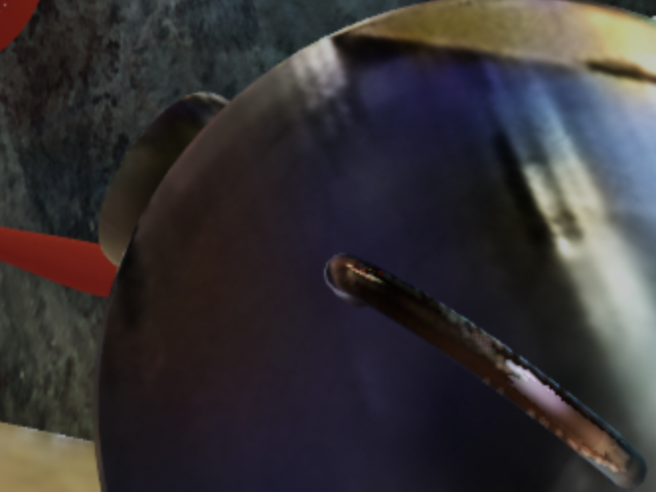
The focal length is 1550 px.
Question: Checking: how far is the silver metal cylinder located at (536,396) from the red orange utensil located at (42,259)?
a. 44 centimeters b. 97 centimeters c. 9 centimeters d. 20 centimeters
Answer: a.

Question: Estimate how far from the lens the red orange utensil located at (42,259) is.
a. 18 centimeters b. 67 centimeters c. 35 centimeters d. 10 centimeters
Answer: b.

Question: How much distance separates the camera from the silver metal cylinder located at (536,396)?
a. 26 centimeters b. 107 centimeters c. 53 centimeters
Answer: a.

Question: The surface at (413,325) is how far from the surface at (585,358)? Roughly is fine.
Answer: 4 centimeters

